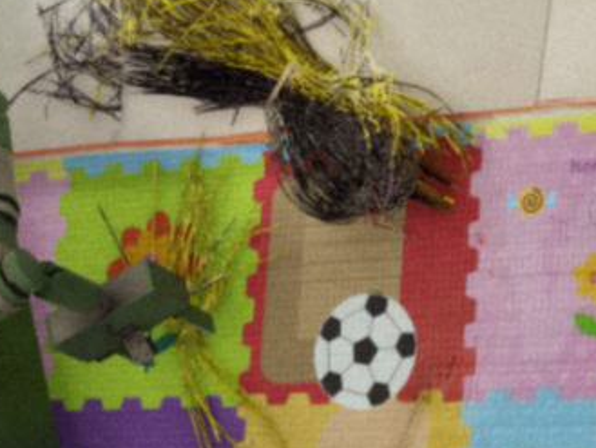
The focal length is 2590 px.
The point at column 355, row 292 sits 303 cm from the camera.
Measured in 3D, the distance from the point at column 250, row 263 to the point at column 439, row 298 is 27 cm.
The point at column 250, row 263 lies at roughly 312 cm from the camera.
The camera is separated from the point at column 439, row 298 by 297 cm.
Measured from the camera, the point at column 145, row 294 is 294 cm away.
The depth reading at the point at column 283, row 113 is 310 cm.
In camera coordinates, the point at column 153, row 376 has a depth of 316 cm.
